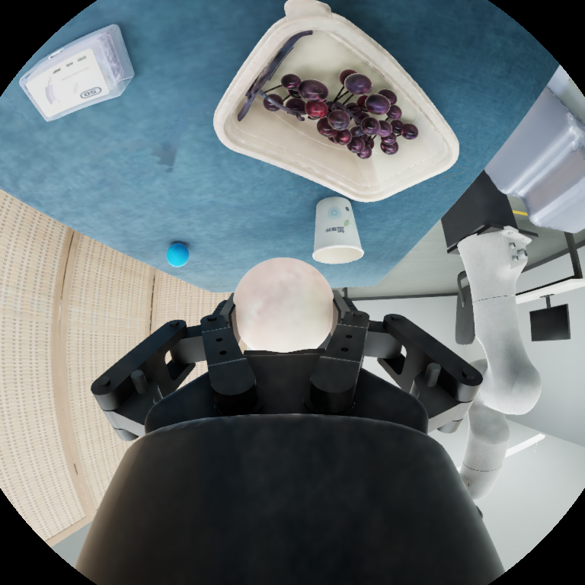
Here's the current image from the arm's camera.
### Can you tell if the blue ball seen at (180, 254) is closer to the camera than the light beige ball seen at (286, 309)?
No.

### Can you tell if the white paper cup seen at (335, 218) is closer to the camera than the plastic box seen at (119, 79)?
No.

### Can you tell if the surface at (278, 371) is closer to the camera than the surface at (309, 93)?
Yes.

